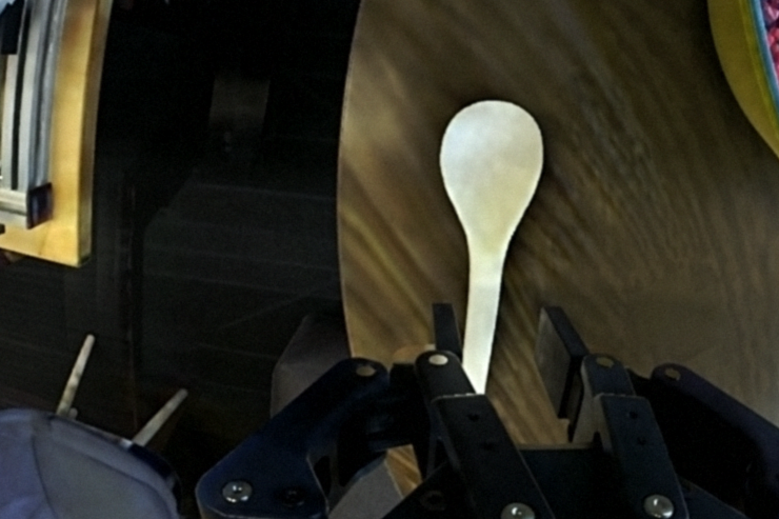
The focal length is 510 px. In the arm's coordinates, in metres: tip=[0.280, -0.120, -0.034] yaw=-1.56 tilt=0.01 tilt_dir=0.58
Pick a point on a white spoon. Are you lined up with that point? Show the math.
White spoon: pixel (476, 154)
Where the gripper would land: (484, 302)
Error right in the picture ≈ -0.006 m
Error up in the picture ≈ 0.055 m
Picture right, in the arm's axes = (cos(yaw), sin(yaw)) = (cos(-1.56), sin(-1.56)) = (0.011, -1.000)
Picture up, in the arm's axes = (-sin(yaw), cos(yaw)) = (1.000, 0.011)
Move = error right × picture right + error up × picture up = -0.006 × (0.011, -1.000) + 0.055 × (1.000, 0.011) = (0.055, 0.007) m
New position = tip + move = (0.280, -0.120) + (0.055, 0.007) = (0.335, -0.113) m
Distance to move = √(0.055² + 0.007²) = 0.055 m
Lined up (within 0.02 m)? 0.055 ≥ 0.02, so no
